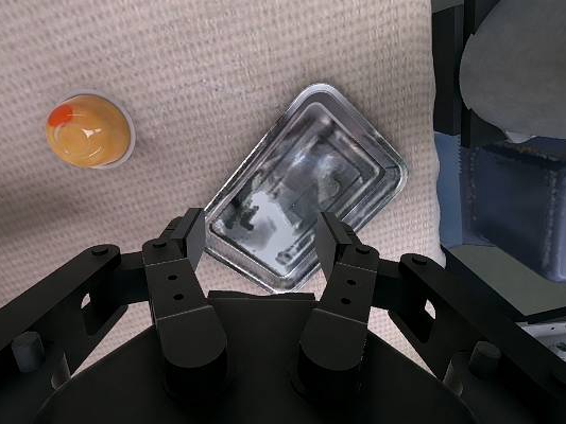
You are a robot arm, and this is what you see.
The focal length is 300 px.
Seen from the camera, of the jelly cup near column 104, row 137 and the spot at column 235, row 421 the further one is the jelly cup near column 104, row 137.
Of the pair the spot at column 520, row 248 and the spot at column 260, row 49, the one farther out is the spot at column 520, row 248.
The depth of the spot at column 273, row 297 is 8.7 cm.
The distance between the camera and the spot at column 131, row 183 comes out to 36.1 cm.
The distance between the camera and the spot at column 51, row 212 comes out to 36.3 cm.
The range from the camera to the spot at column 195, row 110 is 33.6 cm.
